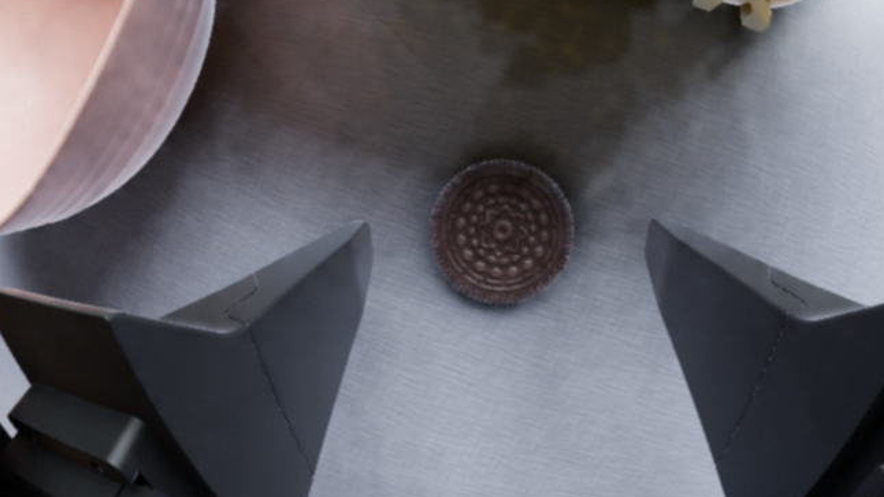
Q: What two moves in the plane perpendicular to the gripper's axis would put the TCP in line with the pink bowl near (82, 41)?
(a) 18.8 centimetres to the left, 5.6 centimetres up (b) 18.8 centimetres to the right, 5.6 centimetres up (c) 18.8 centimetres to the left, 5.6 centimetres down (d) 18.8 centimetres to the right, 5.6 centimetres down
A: (a)
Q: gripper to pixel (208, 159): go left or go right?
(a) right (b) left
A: (b)
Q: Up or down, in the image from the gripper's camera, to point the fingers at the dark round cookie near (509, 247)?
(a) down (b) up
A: (a)
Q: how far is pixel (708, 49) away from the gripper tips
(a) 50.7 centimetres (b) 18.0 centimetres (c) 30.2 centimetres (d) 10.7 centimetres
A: (d)
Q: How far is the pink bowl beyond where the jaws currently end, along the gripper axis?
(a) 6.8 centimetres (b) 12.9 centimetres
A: (a)
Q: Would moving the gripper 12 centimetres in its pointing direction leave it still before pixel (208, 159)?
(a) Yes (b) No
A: (b)
